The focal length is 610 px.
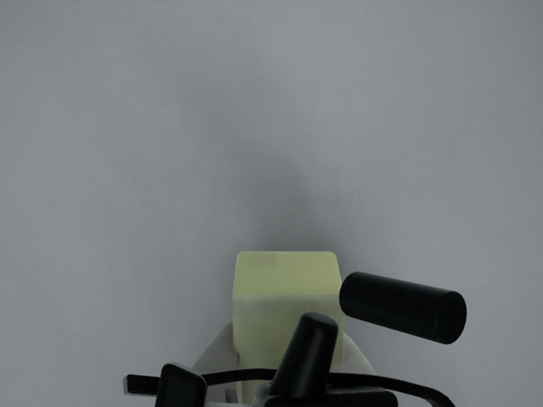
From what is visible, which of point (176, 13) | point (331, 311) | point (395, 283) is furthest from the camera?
point (176, 13)

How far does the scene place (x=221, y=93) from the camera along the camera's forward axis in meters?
0.153

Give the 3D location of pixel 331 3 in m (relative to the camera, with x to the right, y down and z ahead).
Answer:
(0.014, -0.047, 0.145)

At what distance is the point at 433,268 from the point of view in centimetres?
17.2

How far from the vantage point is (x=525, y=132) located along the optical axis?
15.7 centimetres

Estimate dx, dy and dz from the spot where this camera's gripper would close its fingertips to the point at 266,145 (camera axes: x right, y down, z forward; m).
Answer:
(0.002, -0.041, 0.029)

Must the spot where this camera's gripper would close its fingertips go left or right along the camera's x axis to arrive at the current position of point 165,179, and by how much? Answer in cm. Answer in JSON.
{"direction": "left", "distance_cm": 2.5}

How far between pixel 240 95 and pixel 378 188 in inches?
1.73

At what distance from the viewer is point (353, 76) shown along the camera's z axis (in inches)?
5.96

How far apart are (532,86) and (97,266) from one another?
0.124 meters

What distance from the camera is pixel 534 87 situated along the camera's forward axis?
15.3 cm

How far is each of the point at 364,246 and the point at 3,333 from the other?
0.108 m

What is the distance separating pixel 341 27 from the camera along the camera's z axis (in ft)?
0.481

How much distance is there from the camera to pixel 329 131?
15.7 centimetres

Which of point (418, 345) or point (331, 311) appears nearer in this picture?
point (331, 311)

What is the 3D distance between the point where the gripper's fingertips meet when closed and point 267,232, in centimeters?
4.3

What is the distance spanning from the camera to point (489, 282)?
0.174 metres

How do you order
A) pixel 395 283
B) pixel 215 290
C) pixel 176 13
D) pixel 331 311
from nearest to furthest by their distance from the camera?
pixel 395 283 → pixel 331 311 → pixel 176 13 → pixel 215 290

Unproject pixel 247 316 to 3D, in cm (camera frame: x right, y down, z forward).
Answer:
(-0.5, 2.1, 11.4)

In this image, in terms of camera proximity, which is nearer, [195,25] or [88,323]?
[195,25]

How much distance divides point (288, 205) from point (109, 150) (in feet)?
0.160

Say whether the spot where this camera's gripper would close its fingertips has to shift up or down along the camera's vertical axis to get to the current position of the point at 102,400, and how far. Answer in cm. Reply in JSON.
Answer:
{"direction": "down", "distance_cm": 3.5}

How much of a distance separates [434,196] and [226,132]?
0.190 ft

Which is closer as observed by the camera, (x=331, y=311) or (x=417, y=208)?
(x=331, y=311)

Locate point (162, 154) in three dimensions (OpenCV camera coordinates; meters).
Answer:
(-0.028, -0.013, 0.159)

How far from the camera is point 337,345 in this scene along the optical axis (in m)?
0.116
